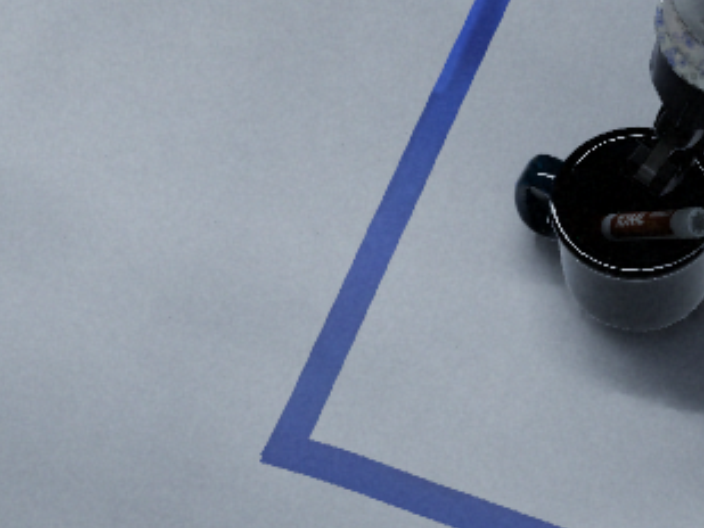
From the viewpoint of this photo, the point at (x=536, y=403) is 4 feet away.
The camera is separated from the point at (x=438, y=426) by 4 feet.
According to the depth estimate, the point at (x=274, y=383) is 4 feet from the camera.
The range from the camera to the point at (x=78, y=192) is 4 feet.
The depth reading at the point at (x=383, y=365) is 4 feet.
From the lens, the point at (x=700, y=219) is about 4 feet away.
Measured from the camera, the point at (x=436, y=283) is 4 feet away.
